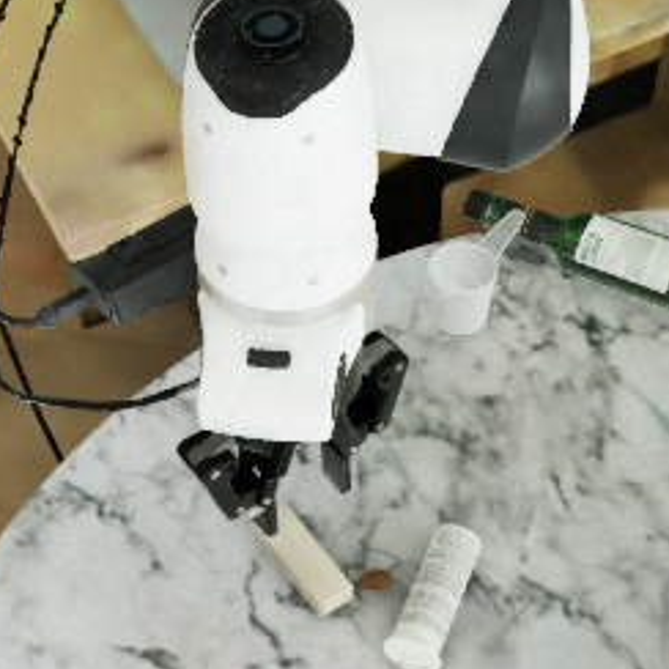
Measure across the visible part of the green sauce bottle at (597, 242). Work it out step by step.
Actual span: about 4.7 cm
Edge pixels: (585, 279), (608, 214)
Apparent span = sqrt((608 - 585)^2 + (279 - 214)^2) = 69 px
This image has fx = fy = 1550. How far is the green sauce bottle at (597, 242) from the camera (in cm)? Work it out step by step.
Distance from the camera = focal length * actual span / apparent span = 1550 * 4.7 / 69 = 105.6 cm
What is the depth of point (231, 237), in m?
0.70
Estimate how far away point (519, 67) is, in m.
0.70
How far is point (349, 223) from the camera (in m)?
0.70
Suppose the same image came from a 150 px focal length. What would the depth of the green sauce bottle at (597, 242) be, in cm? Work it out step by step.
Distance from the camera = focal length * actual span / apparent span = 150 * 4.7 / 69 = 10.2 cm
